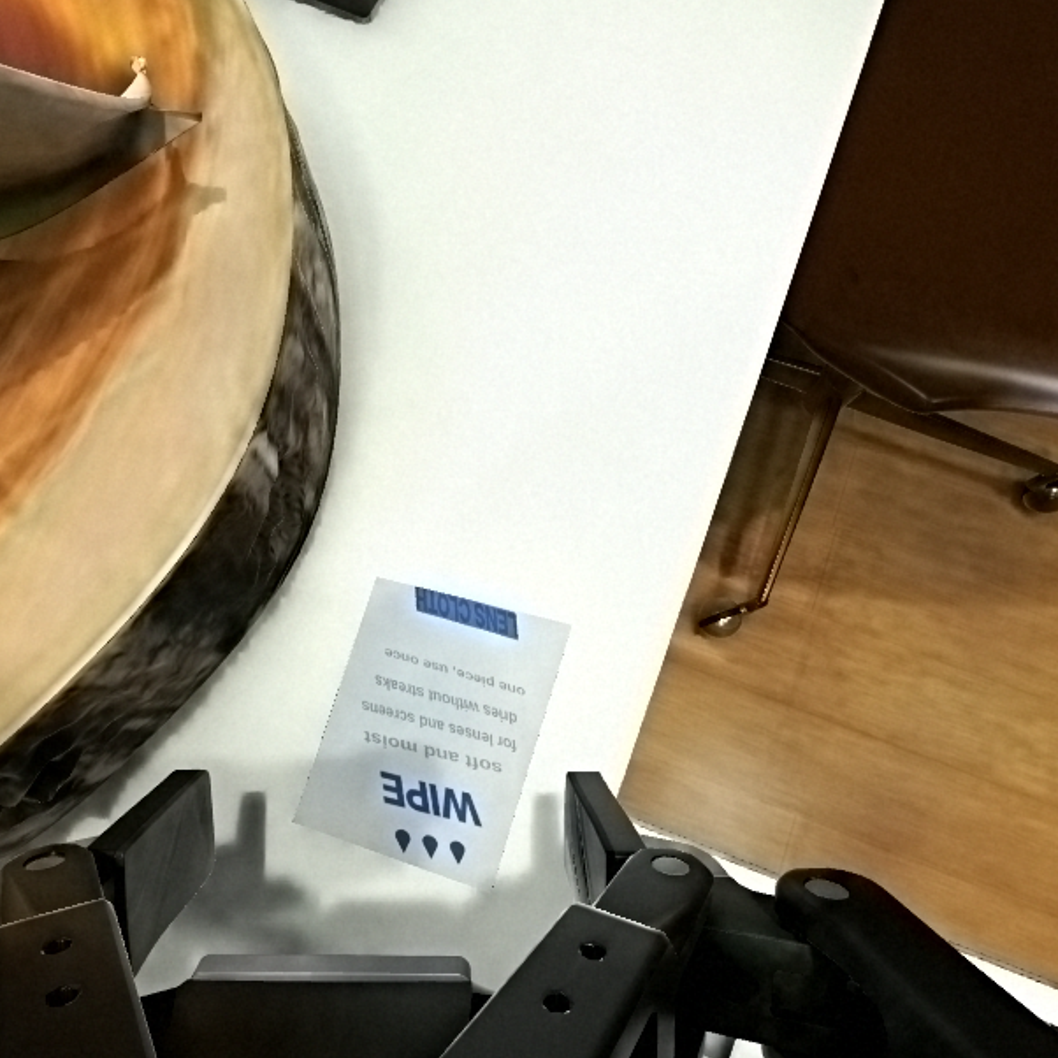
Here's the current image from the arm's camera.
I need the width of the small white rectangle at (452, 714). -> Around 5.9 centimeters, I'd say.
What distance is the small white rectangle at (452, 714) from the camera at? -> About 19.2 centimeters.
